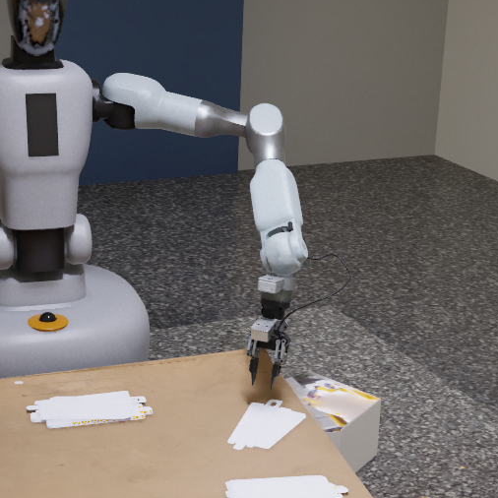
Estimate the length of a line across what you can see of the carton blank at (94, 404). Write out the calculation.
True size: about 22.8 cm
Edges: (28, 406), (132, 404)
Apparent size = sqrt((132 - 28)^2 + (406 - 404)^2) = 104 px
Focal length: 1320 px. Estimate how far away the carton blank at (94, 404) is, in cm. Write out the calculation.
Distance from the camera = focal length * true size / apparent size = 1320 * 22.8 / 104 = 289.4 cm
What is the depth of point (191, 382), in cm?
309.3
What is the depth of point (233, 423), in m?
2.91
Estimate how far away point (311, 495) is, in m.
2.60
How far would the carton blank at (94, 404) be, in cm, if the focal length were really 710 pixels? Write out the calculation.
Distance from the camera = focal length * true size / apparent size = 710 * 22.8 / 104 = 155.7 cm
